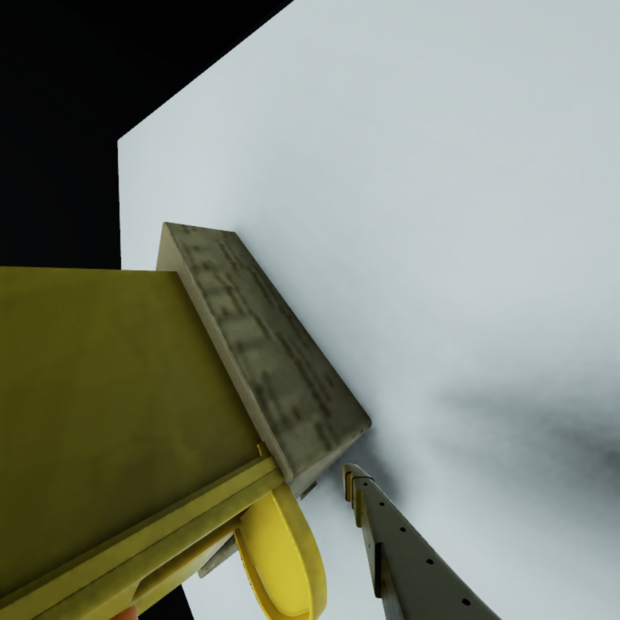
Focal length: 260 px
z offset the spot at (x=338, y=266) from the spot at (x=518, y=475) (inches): 3
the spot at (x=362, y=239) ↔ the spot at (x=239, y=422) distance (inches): 5
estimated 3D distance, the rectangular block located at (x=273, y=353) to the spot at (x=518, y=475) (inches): 6
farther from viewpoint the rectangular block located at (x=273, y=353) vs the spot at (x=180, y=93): spot at (x=180, y=93)
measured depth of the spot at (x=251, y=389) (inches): 6
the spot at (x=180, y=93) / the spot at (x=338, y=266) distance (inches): 15
